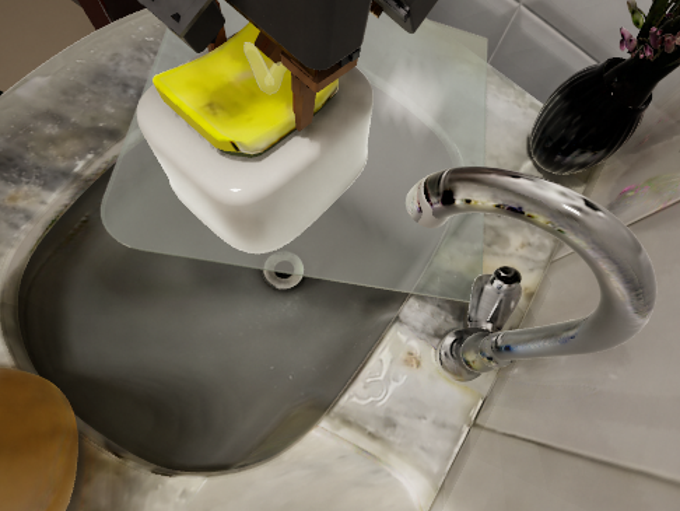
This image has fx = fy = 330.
- point (267, 284)/the pink flower plant located at (616, 108) farther from lens: Point (267, 284)
- more remote of the chrome faucet lever located at (487, 294) and the chrome faucet spout located at (621, 291): The chrome faucet lever
- the white plastic tub located at (274, 199)/point (153, 343) closer to camera: The white plastic tub located at (274, 199)
- sensor-to-point (245, 220) distance: 0.28 metres
